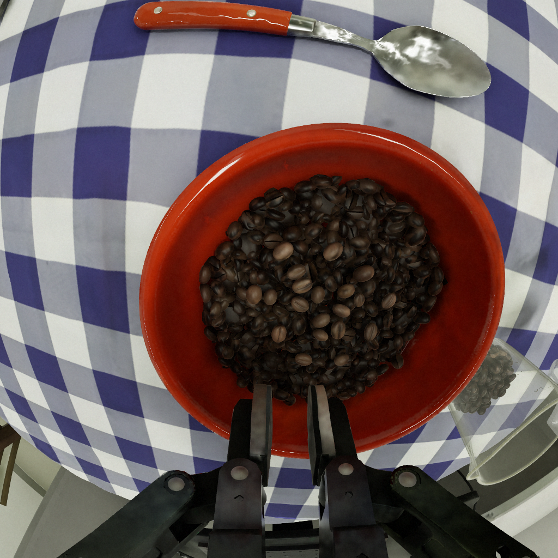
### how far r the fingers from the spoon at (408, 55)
About 7.2 in.

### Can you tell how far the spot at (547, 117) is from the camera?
About 4.6 in.

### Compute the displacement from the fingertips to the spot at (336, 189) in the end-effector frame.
0.9 in to the right, 3.2 in up and 1.6 in forward.

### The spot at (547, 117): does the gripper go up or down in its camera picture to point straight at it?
Up.

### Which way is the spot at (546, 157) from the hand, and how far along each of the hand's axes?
7.3 in to the right, 4.8 in up and 2.4 in forward.

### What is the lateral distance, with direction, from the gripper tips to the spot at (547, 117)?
7.4 in to the right.

